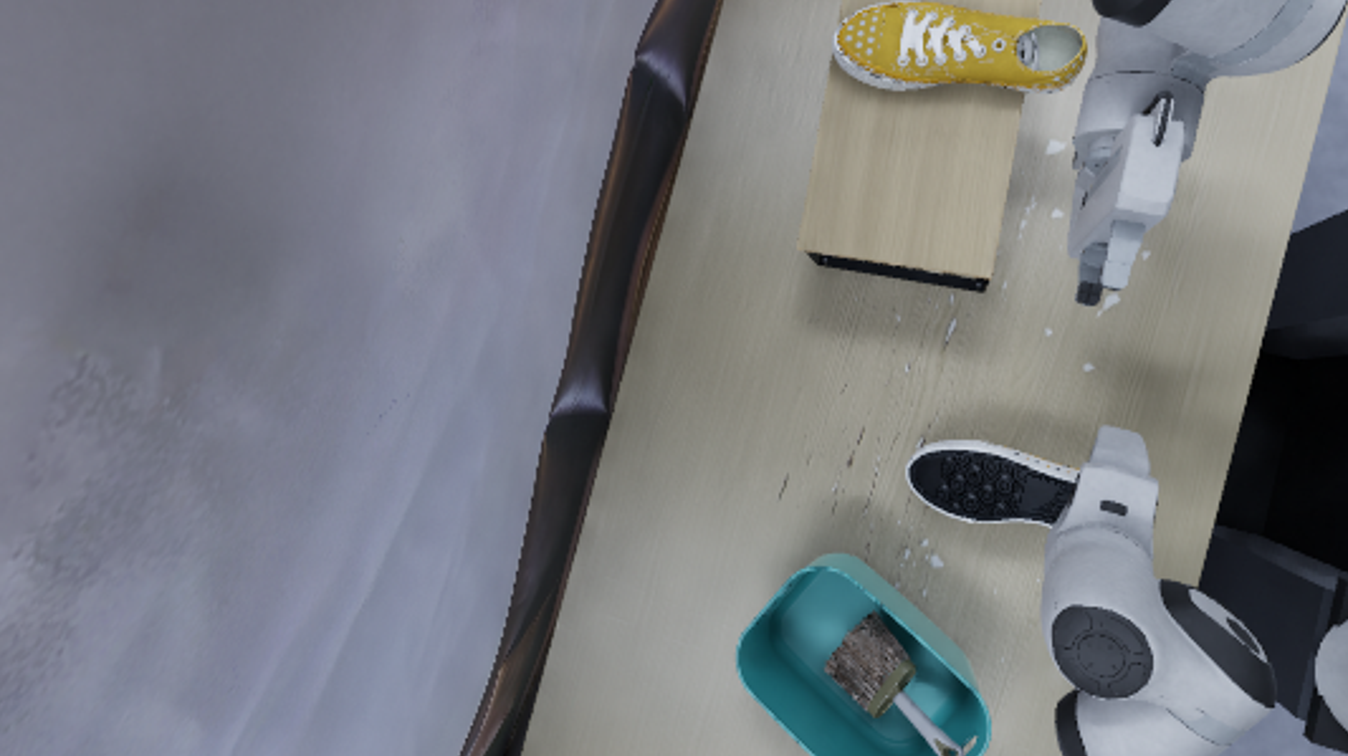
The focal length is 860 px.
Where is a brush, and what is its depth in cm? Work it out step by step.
Location: (863, 651)
Edge pixels: (844, 636), (963, 754)
Size in pixels = √((963 − 844)² + (754 − 636)²) = 168 px
Physical size ≈ 17.6 cm
Depth = focal length × physical size ÷ size in pixels = 860 × 17.6 ÷ 168 = 90.1 cm
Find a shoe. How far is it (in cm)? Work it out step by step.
Location: (1020, 484)
Edge pixels: (979, 523), (998, 445)
Size in pixels = √((998 − 979)² + (523 − 445)²) = 80 px
Physical size ≈ 8.8 cm
Depth = focal length × physical size ÷ size in pixels = 860 × 8.8 ÷ 80 = 94.6 cm
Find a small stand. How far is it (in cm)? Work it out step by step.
Location: (883, 158)
Edge pixels: (812, 157), (1006, 193)
Size in pixels = √((1006 − 812)² + (193 − 157)²) = 197 px
Physical size ≈ 19.8 cm
Depth = focal length × physical size ÷ size in pixels = 860 × 19.8 ÷ 197 = 86.4 cm
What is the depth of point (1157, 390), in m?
0.961
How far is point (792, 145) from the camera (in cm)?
107.8
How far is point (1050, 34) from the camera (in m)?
0.836
